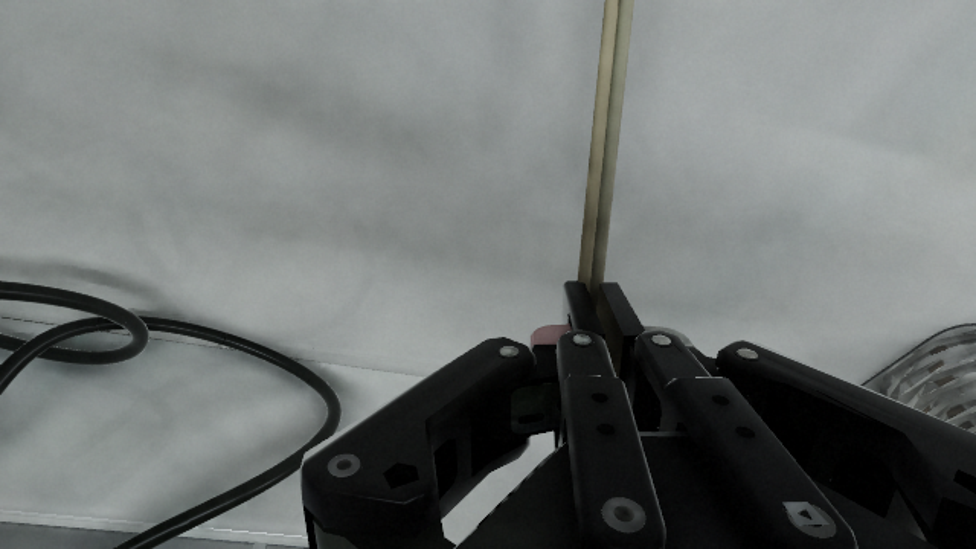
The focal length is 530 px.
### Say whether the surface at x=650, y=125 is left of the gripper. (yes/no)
no

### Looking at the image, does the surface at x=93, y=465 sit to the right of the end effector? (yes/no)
no

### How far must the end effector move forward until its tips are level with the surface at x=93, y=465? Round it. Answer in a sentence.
In the gripper's forward direction, the gap from the tips to the surface at x=93, y=465 measures 0.05 m.

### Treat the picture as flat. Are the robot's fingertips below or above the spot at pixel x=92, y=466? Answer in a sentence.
In the picture, the robot's fingertips are above the spot at pixel x=92, y=466.

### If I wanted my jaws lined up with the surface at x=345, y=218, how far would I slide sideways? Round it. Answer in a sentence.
With respect to the gripper tips, the lateral displacement of the surface at x=345, y=218 is 0.10 m left.

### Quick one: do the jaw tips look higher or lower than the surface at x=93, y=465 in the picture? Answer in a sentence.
The jaw tips are higher in the picture.

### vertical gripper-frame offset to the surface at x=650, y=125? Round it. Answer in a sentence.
The TCP, moving up or down in the tool frame to center on the surface at x=650, y=125, needs to go 0.05 m up.

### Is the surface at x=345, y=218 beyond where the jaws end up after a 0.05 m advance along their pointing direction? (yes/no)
yes

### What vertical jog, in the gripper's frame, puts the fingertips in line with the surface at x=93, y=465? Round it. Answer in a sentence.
The up/down move of the end effector in its own frame that lines it up with the surface at x=93, y=465 is 0.11 m down.

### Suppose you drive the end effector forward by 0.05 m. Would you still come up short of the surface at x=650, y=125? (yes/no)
yes

